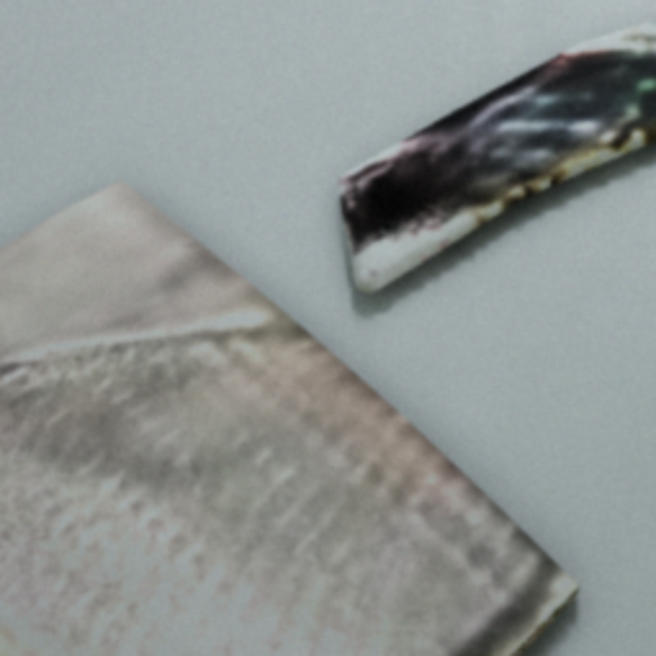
Of the point at (160, 140) and the point at (541, 492), the more distant from the viewpoint is the point at (160, 140).
The camera's distance to the point at (582, 16) comes out to twelve inches.
The picture puts the bent flat strip near (590, 88) at a depth of eleven inches.
In this photo, of the point at (518, 245) and the point at (96, 158), the more distant one is the point at (96, 158).
The segment joining the bent flat strip near (590, 88) and the point at (518, 245) has a length of two inches.
Of the point at (160, 626) and the point at (340, 104), the camera is closer to the point at (160, 626).
The segment joining the point at (541, 492) and the point at (160, 140) has a length of six inches.
As the crow flies, the point at (160, 626) to the point at (96, 158) is six inches.
